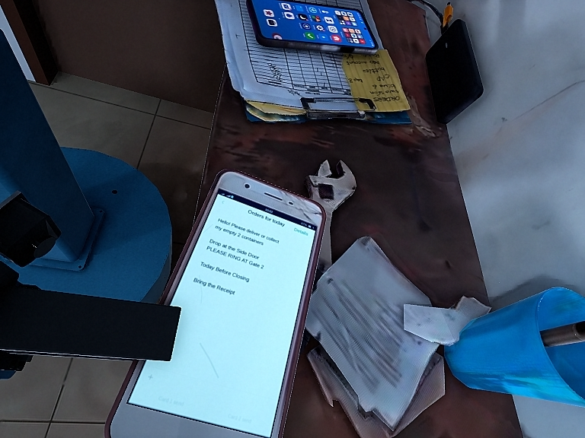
Prompt: Not the pixel distance, the real one: how far is the smartphone seen at (327,27) from the black power bank seen at (452,84) in metres?
Response: 0.18 metres

Prompt: Checking: how far is the black power bank seen at (452,84) from my camera right now in metres?
Response: 0.41 metres

Prompt: Is the clipboard seen at (313,89) nearer the camera than the crumpled paper slips seen at (373,296), or is it the reverse?
Response: The crumpled paper slips

Prompt: distance from the paper scrap seen at (430,321) to the clipboard seen at (313,89) in metres?
Response: 0.27 metres

Prompt: Check: the paper scrap seen at (430,321) nearer than 0.4 metres to camera?
Response: Yes

Prompt: Estimate the depth separation of point (130,224) relative to the smartphone seen at (327,27). In metres, please.
Response: 0.50 metres

Prompt: So how far away from us is point (233,35) in this picture in metres?
Response: 0.37 metres

